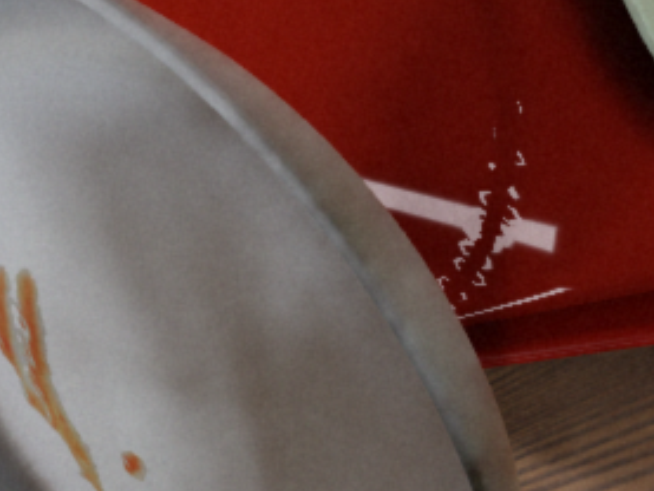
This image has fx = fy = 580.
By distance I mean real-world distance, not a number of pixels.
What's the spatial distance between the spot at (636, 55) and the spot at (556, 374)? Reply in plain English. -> That's roughly 3.9 inches.
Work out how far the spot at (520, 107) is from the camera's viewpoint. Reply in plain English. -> The camera is 6.1 inches from the spot at (520, 107).
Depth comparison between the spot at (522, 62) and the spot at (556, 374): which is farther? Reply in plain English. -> That's the spot at (556, 374).
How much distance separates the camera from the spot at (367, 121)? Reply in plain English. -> Approximately 7.6 inches.
